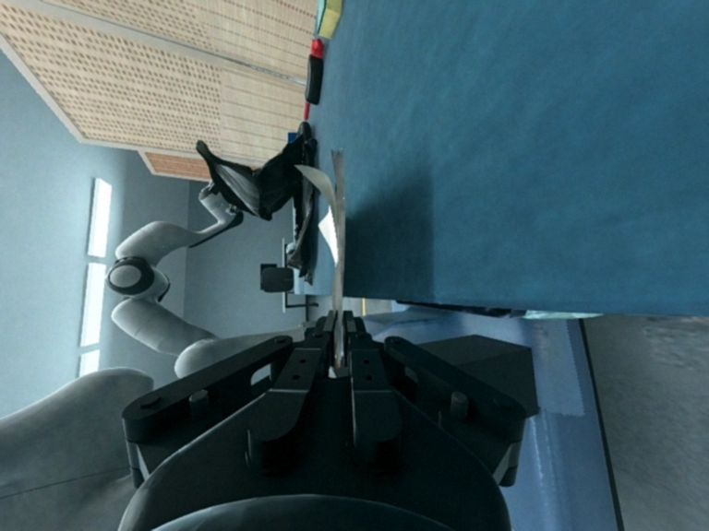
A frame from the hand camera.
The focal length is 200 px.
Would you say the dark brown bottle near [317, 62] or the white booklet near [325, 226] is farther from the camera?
the dark brown bottle
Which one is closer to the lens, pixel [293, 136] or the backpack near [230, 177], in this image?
the backpack near [230, 177]
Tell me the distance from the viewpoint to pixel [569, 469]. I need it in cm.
43.0 centimeters
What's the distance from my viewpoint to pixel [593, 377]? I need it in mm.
515 millimeters
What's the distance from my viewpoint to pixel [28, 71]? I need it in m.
0.731 meters
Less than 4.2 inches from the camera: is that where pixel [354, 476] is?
yes
